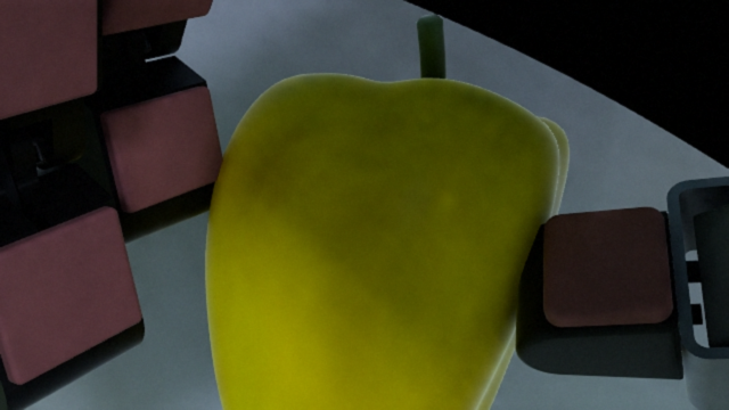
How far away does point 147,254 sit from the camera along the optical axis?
280 millimetres

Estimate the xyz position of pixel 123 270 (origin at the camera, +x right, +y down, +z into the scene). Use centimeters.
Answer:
(-3.9, 1.1, 13.7)

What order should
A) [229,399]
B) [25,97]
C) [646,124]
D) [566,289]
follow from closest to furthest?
[25,97], [566,289], [229,399], [646,124]

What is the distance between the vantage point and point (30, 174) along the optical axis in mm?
132

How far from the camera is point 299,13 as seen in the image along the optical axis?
28.0 cm

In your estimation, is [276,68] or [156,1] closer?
[156,1]

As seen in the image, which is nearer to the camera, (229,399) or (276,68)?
(229,399)

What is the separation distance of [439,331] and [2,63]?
8.2 cm

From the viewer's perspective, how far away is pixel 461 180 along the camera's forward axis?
0.146 m

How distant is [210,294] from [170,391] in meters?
0.128

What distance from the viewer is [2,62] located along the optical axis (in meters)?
0.112

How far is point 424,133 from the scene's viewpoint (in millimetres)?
147

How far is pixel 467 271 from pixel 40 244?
70mm

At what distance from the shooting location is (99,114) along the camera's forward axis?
0.484 ft

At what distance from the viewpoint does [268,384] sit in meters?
0.153

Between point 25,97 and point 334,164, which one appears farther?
point 334,164

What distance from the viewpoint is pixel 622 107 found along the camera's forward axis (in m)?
0.271

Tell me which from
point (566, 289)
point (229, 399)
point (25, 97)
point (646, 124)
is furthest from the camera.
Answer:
point (646, 124)

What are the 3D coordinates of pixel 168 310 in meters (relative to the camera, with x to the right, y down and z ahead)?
(-0.065, 0.035, 0.279)

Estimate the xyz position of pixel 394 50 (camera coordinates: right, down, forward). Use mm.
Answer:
(10, -51, 277)

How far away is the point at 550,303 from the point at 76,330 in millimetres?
77

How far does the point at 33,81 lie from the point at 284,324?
0.198 feet

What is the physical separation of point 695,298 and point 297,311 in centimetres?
16.6
